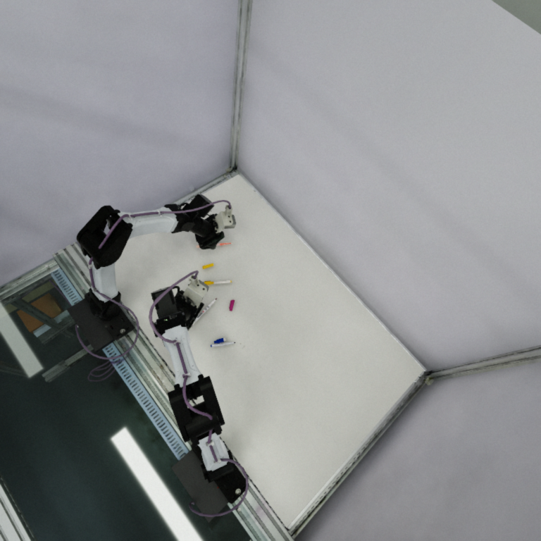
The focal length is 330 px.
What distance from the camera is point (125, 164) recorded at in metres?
1.11

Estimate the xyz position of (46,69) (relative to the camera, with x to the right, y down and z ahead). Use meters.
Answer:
(-0.503, -0.451, 0.748)

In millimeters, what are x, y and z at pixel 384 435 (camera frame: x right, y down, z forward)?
(406, 590, 1192)

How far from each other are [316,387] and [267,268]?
0.47 meters

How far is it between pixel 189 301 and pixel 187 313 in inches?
1.59

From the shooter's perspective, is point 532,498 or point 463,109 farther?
point 463,109

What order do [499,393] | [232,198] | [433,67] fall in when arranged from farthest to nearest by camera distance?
[232,198] > [499,393] > [433,67]

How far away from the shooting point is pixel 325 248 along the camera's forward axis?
4.456 feet

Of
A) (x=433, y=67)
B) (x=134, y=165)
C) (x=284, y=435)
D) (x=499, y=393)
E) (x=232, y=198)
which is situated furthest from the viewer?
(x=232, y=198)

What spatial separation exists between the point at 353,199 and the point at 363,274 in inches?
12.49

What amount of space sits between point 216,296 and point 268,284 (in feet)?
0.66

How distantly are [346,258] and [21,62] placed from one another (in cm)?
107.9

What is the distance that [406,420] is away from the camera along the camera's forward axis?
1160 millimetres

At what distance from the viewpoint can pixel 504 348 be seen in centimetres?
94.8

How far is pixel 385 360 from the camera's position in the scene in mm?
1236

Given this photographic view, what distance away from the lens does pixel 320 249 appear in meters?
1.39

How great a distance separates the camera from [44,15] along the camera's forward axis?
2.205ft

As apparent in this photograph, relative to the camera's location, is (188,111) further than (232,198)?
No

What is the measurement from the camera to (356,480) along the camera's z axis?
1068mm

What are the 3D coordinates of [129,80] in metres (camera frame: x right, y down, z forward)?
(-0.380, -0.511, 0.899)

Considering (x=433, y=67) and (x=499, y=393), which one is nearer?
(x=433, y=67)

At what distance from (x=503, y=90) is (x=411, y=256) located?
502mm

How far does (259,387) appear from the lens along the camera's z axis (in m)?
1.13
